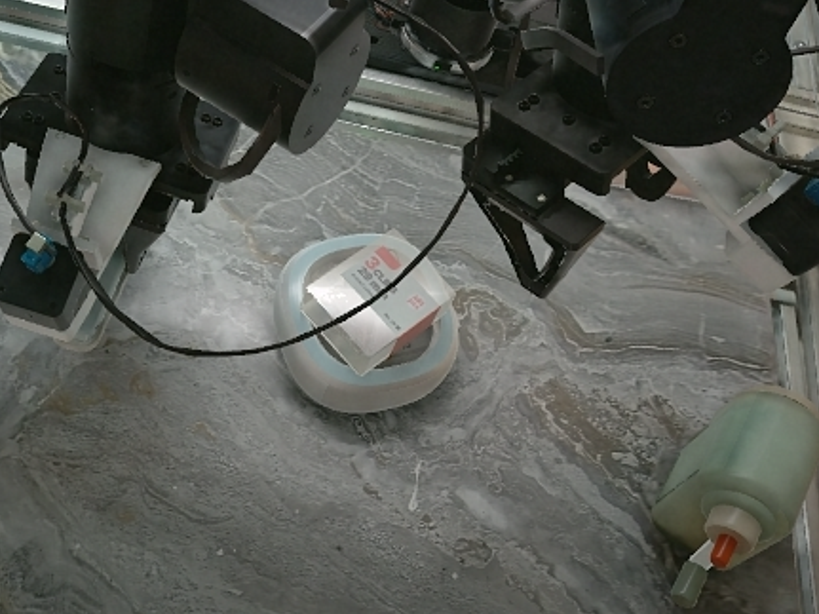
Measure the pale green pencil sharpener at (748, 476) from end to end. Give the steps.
Physical size: about 10.9 cm
Edge pixels: (682, 549), (815, 405)
Apparent size = sqrt((815 - 682)^2 + (549 - 405)^2) = 196 px
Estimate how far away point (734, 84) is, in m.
0.357
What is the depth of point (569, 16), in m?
0.446
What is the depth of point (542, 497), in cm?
62.4
